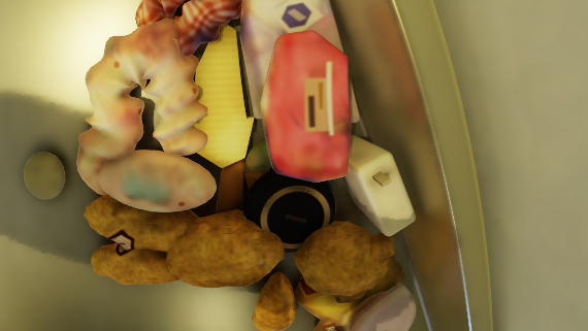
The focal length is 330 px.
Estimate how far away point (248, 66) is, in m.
0.196
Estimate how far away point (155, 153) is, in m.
0.189
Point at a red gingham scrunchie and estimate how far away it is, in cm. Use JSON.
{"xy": [195, 31], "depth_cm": 17.7}
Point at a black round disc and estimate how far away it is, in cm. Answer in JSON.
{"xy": [278, 198], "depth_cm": 22.0}
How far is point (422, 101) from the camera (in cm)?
14.9
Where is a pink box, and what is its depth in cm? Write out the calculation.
Location: (323, 130)
Edge pixels: (300, 31), (310, 181)
Size in pixels = sqrt((310 - 300)^2 + (181 - 31)^2) = 150 px
Physical size ≈ 9.0 cm
Distance = focal length * physical size / size in pixels = 330 * 9.0 / 150 = 19.8 cm
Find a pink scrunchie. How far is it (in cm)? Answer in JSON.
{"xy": [158, 46], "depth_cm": 16.6}
